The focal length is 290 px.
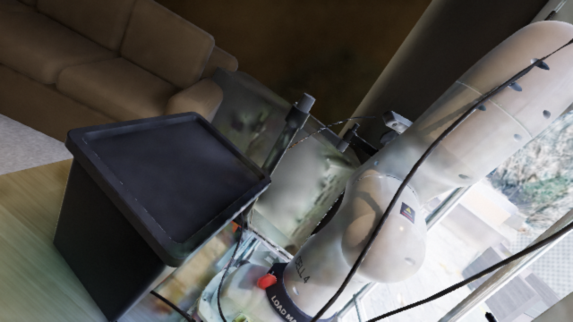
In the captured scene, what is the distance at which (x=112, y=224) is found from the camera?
449 millimetres

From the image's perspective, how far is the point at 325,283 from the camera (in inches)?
16.85

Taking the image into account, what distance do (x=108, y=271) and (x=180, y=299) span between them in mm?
165

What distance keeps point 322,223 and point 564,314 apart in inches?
58.74

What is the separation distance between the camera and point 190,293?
593mm

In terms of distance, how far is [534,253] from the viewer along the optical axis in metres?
0.815

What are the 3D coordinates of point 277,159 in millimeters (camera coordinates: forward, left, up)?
(775, 23, 4)

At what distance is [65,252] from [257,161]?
1.660 meters

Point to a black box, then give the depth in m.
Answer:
(121, 249), 0.444 m

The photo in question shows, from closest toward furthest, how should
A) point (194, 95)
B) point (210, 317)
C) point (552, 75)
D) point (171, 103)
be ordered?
point (552, 75) → point (210, 317) → point (171, 103) → point (194, 95)

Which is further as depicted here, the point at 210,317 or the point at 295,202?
the point at 295,202

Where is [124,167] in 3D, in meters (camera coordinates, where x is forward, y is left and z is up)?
(0.491, 0.274, -0.011)

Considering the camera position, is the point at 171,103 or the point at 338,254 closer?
the point at 338,254

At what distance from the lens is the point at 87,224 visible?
18.74 inches

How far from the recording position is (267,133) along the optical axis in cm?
208.3

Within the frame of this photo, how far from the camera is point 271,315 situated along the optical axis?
0.477 meters

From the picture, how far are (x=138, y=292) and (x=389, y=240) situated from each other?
0.376 metres

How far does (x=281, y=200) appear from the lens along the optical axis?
83.60 inches
